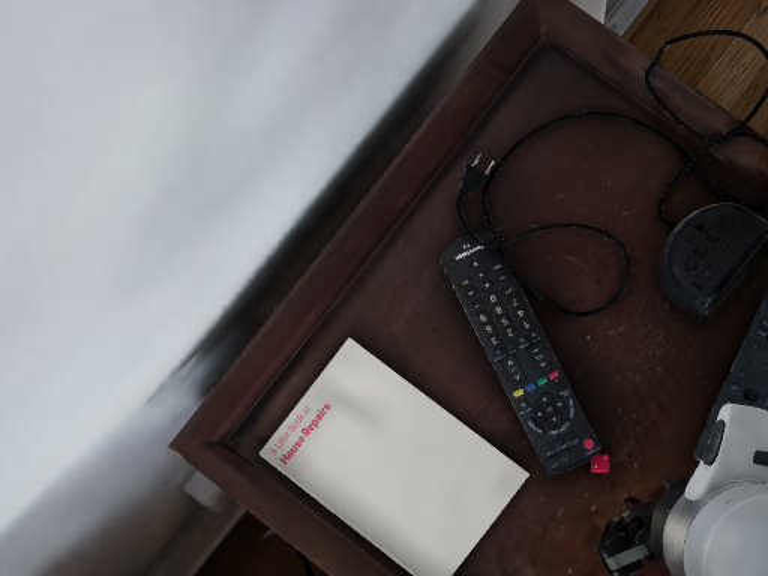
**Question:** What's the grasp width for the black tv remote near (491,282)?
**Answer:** 5 cm

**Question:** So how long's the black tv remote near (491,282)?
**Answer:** 21 cm

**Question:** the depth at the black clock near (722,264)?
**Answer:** 138 cm

